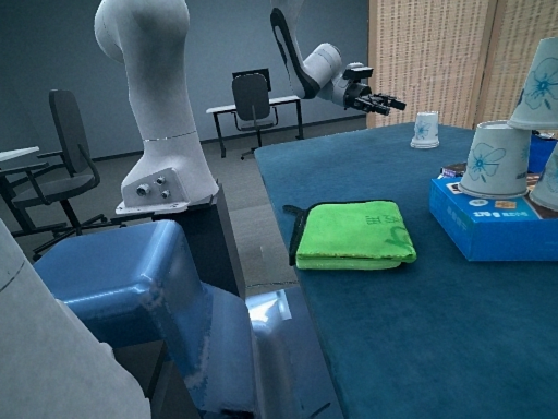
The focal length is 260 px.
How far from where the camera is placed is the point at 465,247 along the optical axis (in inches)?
11.92

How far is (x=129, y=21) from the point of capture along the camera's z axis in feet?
1.289

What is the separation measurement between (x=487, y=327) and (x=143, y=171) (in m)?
0.577

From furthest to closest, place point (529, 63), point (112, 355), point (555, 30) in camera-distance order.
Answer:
1. point (529, 63)
2. point (555, 30)
3. point (112, 355)

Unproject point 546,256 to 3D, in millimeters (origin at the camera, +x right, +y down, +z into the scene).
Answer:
(287, 51, 282)

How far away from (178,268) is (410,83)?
114.2 centimetres

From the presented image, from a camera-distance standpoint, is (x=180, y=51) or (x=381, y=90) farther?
(x=381, y=90)

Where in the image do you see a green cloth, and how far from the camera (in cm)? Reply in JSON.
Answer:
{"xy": [372, 247], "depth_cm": 30.5}

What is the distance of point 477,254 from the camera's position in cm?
29.4

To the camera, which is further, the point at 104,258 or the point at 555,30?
the point at 555,30

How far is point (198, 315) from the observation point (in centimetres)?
44.6

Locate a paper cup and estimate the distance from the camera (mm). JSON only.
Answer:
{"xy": [493, 141], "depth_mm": 299}

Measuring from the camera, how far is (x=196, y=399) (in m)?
0.348

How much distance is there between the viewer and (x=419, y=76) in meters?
1.068

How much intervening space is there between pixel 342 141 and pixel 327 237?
0.679 metres

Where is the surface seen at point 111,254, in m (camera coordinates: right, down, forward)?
(-0.229, 0.062, 0.360)

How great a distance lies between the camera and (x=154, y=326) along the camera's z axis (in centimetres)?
30.5

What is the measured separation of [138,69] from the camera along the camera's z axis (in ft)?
1.467

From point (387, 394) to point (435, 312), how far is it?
0.313ft
